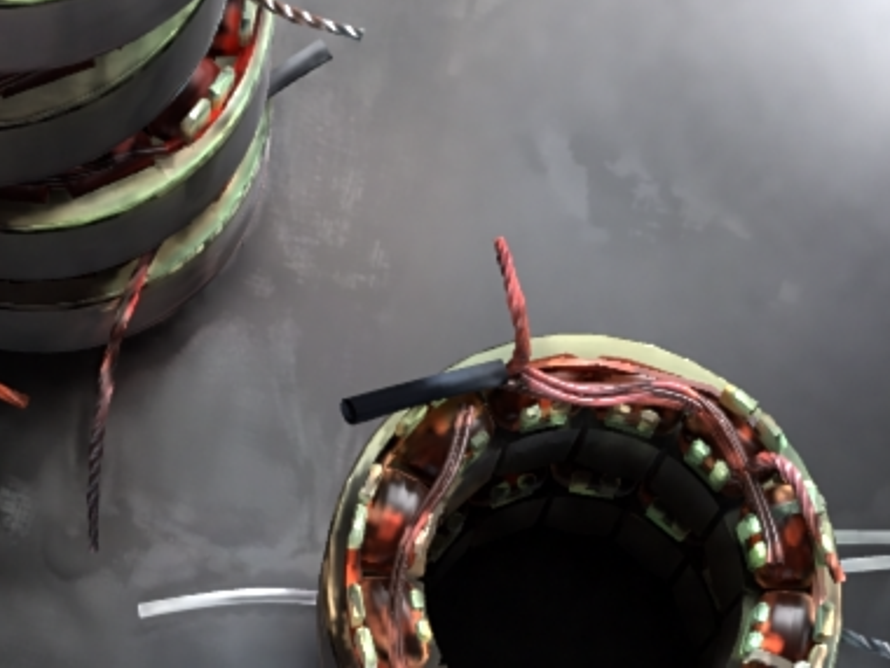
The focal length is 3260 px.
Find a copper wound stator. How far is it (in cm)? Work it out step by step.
Location: (769, 589)
Opposite edges: (360, 452), (795, 452)
Span in pixels = 795 - 360 = 435 px
Real span ~ 10.2 cm
Distance = focal length * real span / span in pixels = 3260 * 10.2 / 435 = 76.4 cm
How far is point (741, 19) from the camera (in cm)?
91.6
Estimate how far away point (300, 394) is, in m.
0.869
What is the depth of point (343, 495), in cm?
75.4
